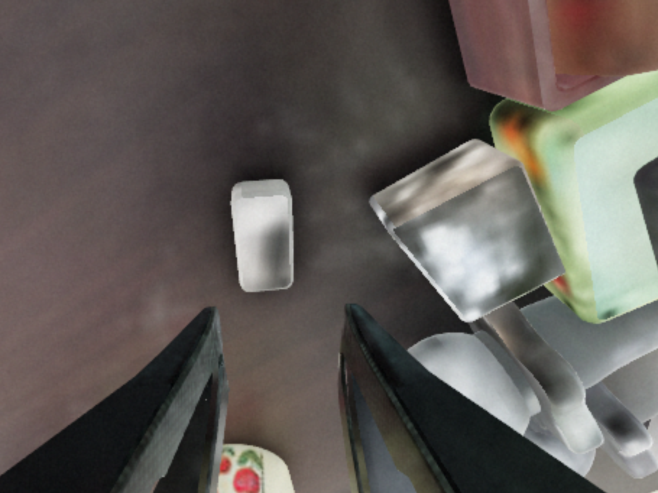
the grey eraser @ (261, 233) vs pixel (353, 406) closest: pixel (353, 406)
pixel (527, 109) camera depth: 12.9 centimetres
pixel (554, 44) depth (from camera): 10.6 centimetres
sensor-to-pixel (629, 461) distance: 17.6 centimetres
